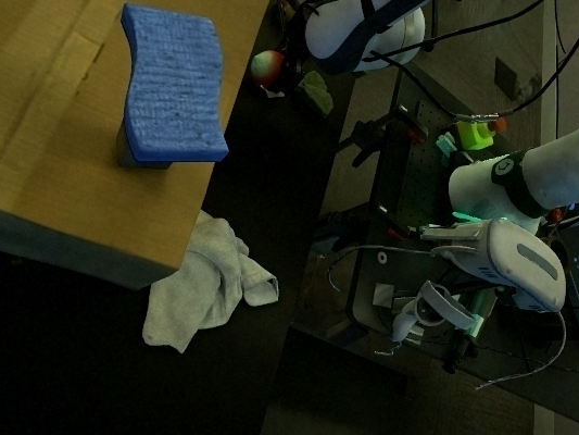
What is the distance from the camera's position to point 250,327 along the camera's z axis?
69.6 cm

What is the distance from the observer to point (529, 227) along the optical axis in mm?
746

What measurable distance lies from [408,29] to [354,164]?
0.45 metres

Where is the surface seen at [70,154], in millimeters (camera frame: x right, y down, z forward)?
(-204, -58, 373)

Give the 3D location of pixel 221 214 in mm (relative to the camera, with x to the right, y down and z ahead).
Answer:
(-123, -5, 716)

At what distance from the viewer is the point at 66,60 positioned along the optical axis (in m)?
0.39

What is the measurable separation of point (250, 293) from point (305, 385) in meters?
0.98

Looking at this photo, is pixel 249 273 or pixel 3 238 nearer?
pixel 3 238

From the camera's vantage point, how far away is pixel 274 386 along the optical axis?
1456mm

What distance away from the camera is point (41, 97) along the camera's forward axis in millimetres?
371

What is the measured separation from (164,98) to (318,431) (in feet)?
5.03

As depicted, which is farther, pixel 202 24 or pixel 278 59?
pixel 278 59

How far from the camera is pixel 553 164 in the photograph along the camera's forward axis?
2.050ft

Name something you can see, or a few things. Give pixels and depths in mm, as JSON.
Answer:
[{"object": "rounded white equipment", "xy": [494, 239], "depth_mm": 557}, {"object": "white cloth", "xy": [189, 296], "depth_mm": 632}, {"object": "blue sponge", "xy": [175, 88], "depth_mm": 278}, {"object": "curved grey-white gadget", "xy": [437, 309], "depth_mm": 582}]

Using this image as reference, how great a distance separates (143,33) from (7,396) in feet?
1.66

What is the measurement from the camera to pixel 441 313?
0.58 metres

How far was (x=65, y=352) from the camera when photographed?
1.826ft

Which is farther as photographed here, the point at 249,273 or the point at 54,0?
the point at 249,273
